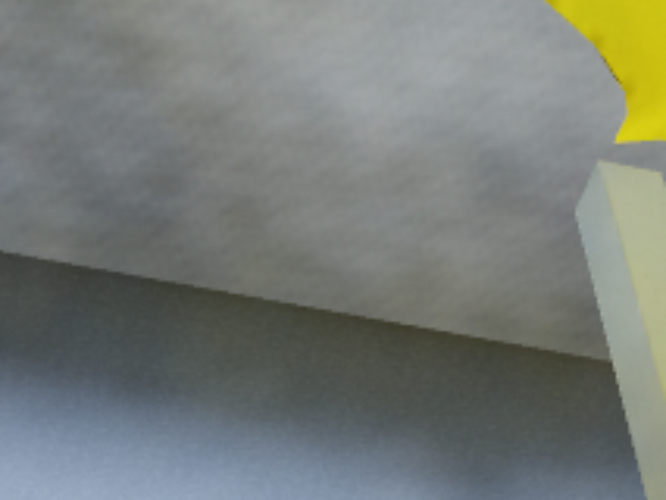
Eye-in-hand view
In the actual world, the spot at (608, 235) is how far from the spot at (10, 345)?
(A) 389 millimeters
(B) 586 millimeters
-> (A)
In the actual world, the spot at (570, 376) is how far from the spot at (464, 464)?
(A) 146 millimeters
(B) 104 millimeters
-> (B)
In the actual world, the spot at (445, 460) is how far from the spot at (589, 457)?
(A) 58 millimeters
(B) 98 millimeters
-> (B)
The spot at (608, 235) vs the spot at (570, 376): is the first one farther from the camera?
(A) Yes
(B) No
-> (B)
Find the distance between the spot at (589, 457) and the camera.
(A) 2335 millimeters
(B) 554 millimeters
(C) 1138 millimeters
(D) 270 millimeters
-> (C)
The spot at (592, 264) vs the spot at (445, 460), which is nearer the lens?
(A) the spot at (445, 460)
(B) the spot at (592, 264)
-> (B)
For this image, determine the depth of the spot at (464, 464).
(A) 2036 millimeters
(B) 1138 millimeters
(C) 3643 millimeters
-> (B)
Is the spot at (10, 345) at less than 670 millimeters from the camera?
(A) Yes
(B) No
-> (B)
